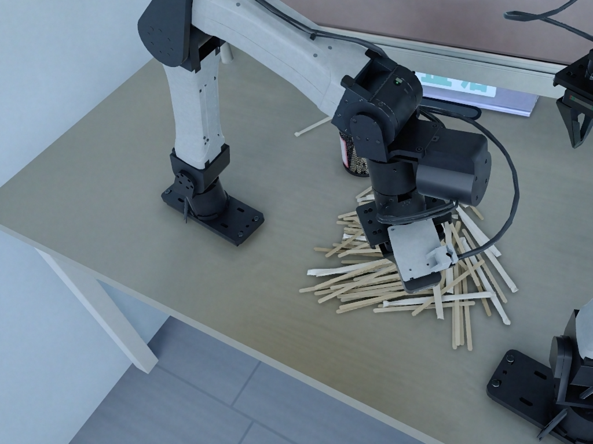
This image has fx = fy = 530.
Q1. Range to the spot at pixel 424,274 in centimetres? Digits only.
A1. 58.2

Q2. Any idea how far the spot at pixel 418,164 is from the wooden stir stick @ 386,261 in centimetres? Digits only.
A2. 28.0

Q3. What is the depth separation between the spot at pixel 484,165 and the wooden stir stick @ 386,261, the farther of the two in centimetres? Digits only.
A3. 26.6

